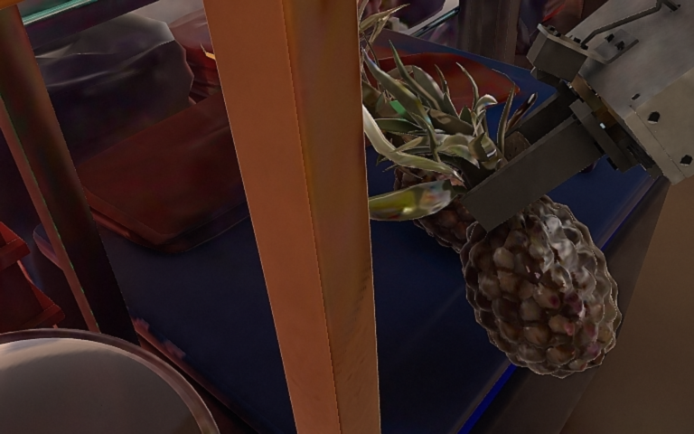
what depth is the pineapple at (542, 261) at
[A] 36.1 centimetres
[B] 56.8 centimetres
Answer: [A] 36.1 centimetres
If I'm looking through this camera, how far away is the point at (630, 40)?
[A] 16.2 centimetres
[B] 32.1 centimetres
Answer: [B] 32.1 centimetres
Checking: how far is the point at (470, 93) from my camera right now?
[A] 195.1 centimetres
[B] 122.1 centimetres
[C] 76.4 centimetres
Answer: [C] 76.4 centimetres
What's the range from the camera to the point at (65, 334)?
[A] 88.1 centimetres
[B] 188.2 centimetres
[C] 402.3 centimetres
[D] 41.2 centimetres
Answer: [D] 41.2 centimetres
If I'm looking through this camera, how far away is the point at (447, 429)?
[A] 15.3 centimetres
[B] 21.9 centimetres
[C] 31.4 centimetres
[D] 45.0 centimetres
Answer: [D] 45.0 centimetres
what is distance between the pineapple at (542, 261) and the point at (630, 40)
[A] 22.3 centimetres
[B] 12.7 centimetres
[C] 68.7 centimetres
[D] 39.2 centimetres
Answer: [B] 12.7 centimetres
